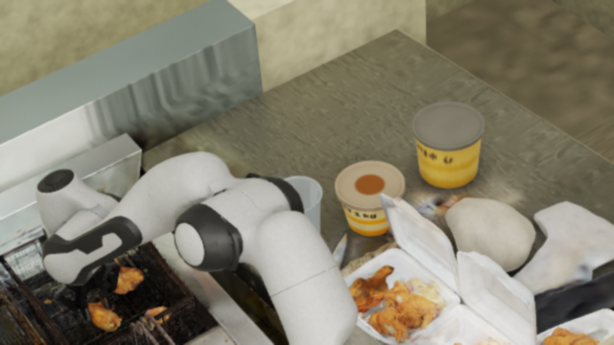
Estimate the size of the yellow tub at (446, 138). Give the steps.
True size ≈ 18.7 cm
Edges: (448, 101), (448, 188)
Size in the image = 188 − 101 = 87 px
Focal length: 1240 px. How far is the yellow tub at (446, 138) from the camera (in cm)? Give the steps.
Distance from the camera = focal length × true size ÷ size in the image = 1240 × 18.7 ÷ 87 = 266.5 cm
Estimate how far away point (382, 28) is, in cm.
307.3
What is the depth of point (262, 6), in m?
2.844
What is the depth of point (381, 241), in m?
2.534
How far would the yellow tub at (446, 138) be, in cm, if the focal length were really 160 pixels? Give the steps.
Distance from the camera = focal length × true size ÷ size in the image = 160 × 18.7 ÷ 87 = 34.4 cm
